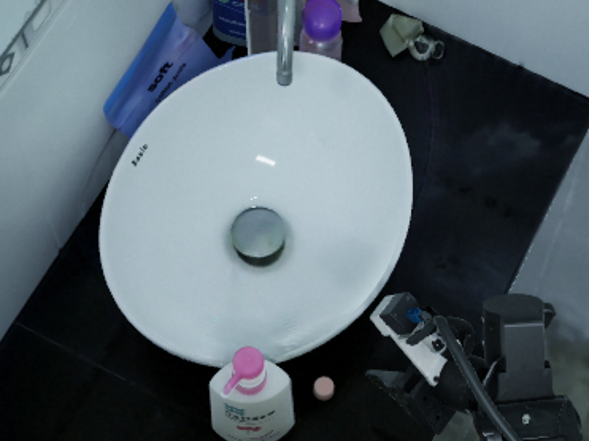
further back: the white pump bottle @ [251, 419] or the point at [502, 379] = white pump bottle @ [251, 419]
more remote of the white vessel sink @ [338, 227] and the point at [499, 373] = white vessel sink @ [338, 227]
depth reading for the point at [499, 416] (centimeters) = 119
